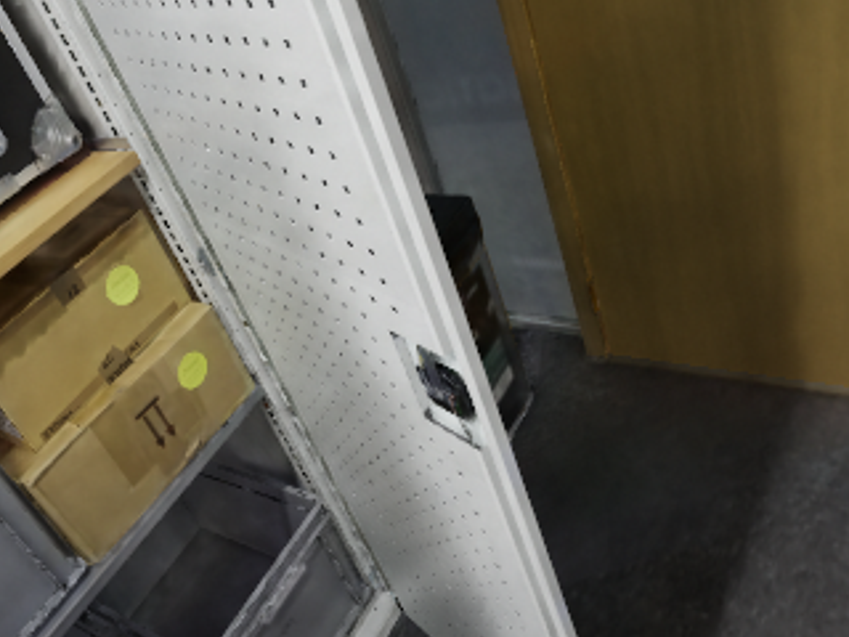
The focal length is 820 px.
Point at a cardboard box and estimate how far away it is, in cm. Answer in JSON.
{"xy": [120, 484], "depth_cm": 130.4}
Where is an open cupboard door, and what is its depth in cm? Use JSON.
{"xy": [375, 394], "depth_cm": 108.7}
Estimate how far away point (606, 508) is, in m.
1.892
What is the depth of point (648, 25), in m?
1.632
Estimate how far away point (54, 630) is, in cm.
121.3
